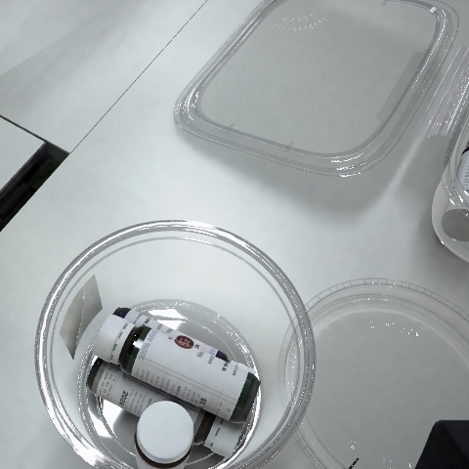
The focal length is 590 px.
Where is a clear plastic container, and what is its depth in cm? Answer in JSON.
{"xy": [265, 106], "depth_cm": 37.8}
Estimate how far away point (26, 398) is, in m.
0.302
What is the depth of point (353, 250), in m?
0.352
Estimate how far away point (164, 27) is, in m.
0.439
